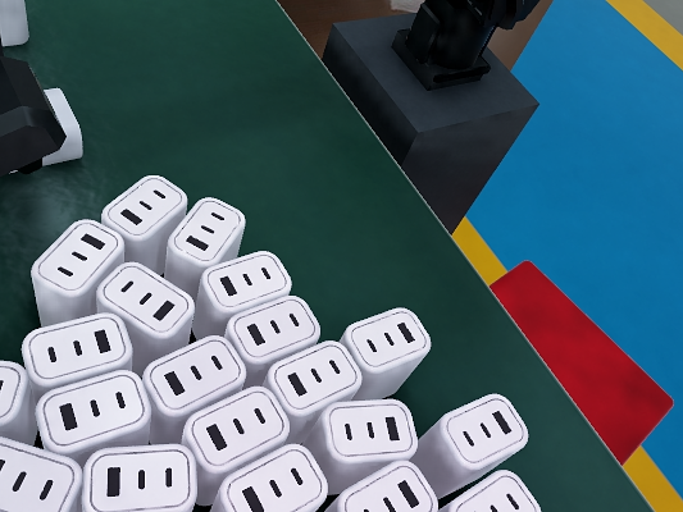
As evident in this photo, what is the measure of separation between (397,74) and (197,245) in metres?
0.294

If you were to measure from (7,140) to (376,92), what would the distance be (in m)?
0.338

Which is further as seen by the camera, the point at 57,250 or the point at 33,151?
the point at 57,250

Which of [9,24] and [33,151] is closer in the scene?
[33,151]

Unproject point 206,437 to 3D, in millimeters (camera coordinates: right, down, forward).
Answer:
(-57, 77, 274)

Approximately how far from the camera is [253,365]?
302mm

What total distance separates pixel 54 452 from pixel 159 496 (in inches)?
1.79

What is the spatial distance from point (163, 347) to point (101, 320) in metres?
0.031

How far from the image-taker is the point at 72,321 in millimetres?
287

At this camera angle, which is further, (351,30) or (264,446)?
(351,30)

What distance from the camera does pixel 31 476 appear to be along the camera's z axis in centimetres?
24.6

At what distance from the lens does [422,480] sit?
289mm

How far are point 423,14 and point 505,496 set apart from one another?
378 millimetres

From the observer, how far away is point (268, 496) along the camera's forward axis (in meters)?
0.267

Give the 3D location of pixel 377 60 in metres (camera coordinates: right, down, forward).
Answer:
(0.031, -0.168, 0.557)

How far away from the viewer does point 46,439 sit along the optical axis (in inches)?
10.04

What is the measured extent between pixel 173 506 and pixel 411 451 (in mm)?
108

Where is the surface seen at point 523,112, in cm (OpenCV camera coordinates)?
(16.1, -12.8, 58.0)

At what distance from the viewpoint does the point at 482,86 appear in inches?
22.70

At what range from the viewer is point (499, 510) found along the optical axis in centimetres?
29.2

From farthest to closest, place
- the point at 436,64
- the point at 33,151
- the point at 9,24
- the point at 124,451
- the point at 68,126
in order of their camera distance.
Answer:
the point at 436,64 > the point at 9,24 > the point at 68,126 > the point at 33,151 > the point at 124,451

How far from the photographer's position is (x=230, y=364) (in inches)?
11.68

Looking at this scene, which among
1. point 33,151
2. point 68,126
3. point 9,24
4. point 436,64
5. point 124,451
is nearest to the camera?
point 124,451
